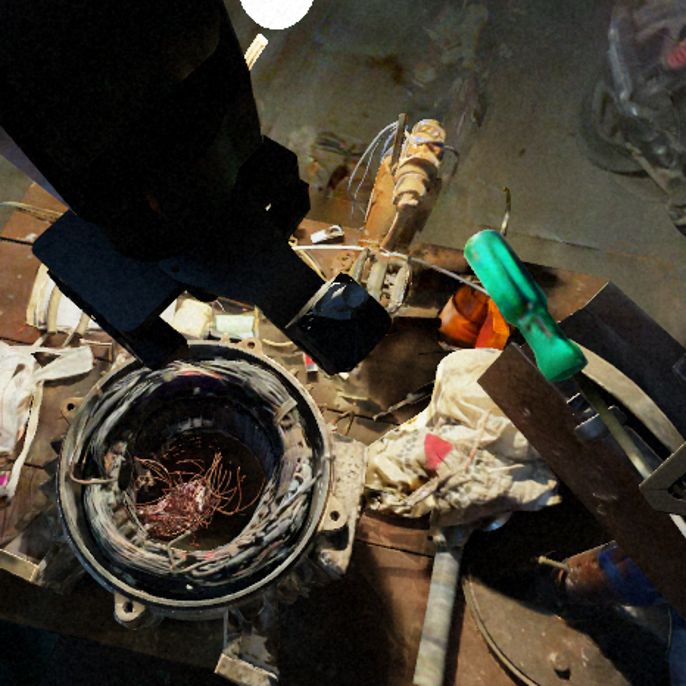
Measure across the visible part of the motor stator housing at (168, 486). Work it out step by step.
Physical size ≈ 28.8 cm
Edges: (60, 406), (309, 591)
Apparent size = √((309 - 60)² + (591 - 406)²) = 310 px
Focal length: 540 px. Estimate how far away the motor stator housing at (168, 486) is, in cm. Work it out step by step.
Depth = focal length · physical size / apparent size = 540 · 28.8 / 310 = 50.2 cm
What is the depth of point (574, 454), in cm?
41.7
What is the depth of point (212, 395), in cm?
55.4
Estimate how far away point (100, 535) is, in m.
0.449
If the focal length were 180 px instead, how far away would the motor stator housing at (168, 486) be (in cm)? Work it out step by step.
Depth = focal length · physical size / apparent size = 180 · 28.8 / 310 = 16.7 cm
